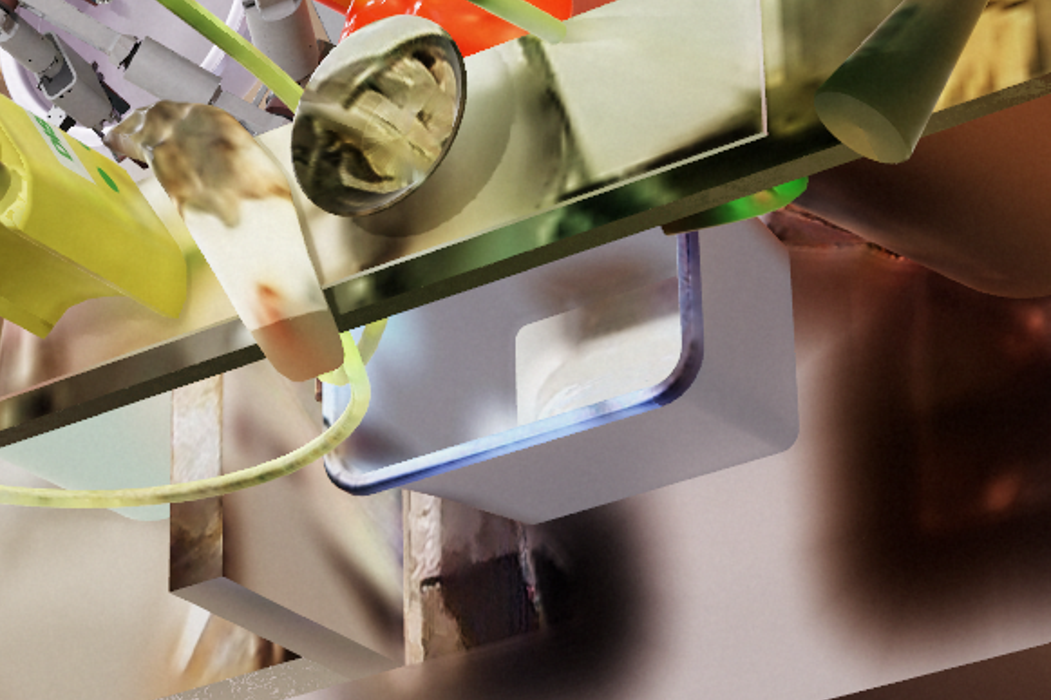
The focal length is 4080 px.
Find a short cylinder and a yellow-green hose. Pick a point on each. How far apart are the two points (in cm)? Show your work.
Short cylinder: pixel (388, 98), depth ~ 361.6 cm
Yellow-green hose: pixel (230, 482), depth ~ 439.6 cm
Difference in the image plane ~ 37.2 cm
Depth difference = 439.6 - 361.6 = 78.0 cm
Total distance = sqrt(difference in the image plane**2 + depth difference**2) = sqrt(37.2**2 + 78.0**2) = 86.4 cm
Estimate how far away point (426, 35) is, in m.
3.56
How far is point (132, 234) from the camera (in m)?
3.65
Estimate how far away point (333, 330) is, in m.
3.56
